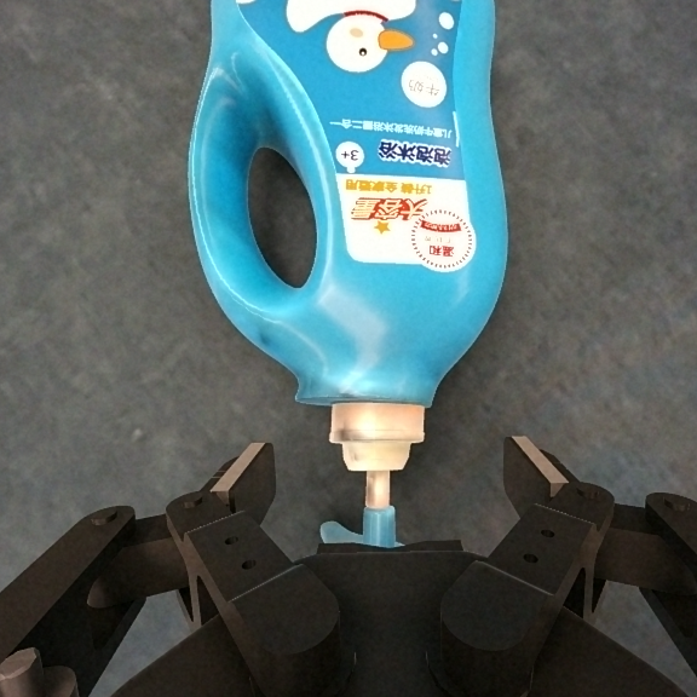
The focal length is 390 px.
Query: Tool tip moves 4 centimeters along its heading. Still short of the blue detergent bottle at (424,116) afterwards?
Result: no
Query: Align with the point at (477,442): left or right?
Result: right
Query: Robot, how far are your fingertips from the point at (242,376)?
Result: 9.3 centimeters
Query: For alignment with the blue detergent bottle, how should the TCP move across and up or down in its own frame?
Result: right 1.3 centimeters / up 12.9 centimeters
Query: How far must you still advance to be level with the point at (477,442)?
Result: 4.2 centimeters
